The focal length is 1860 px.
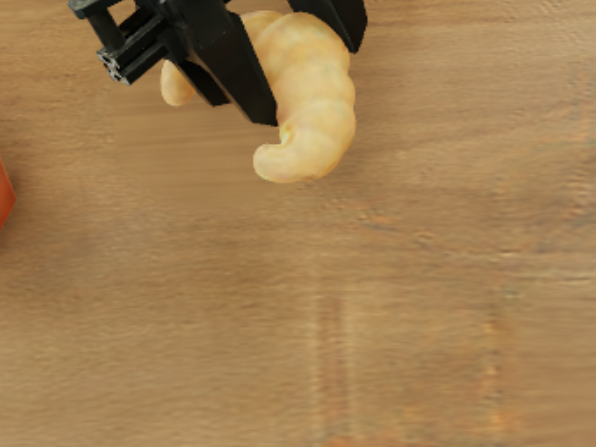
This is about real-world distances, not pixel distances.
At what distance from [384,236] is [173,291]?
7.0 cm

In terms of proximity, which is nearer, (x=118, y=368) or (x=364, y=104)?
(x=118, y=368)

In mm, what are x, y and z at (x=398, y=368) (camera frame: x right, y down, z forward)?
(31, 44, 572)

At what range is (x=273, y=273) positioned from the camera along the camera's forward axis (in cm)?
59.5

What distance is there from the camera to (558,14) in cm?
63.9

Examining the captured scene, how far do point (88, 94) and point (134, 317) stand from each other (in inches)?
3.58

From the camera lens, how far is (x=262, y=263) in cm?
59.7

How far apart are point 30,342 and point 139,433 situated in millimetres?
49

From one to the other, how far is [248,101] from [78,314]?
97 millimetres

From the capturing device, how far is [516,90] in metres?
0.624

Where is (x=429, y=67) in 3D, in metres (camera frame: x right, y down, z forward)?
(0.045, -0.053, 0.632)

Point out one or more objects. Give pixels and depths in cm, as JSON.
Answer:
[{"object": "toy croissant", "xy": [292, 39], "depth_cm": 55.3}]

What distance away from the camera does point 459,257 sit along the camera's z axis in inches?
23.28

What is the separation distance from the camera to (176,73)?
22.37 inches

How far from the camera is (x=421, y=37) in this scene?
639mm

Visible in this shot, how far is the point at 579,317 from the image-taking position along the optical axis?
1.890 feet
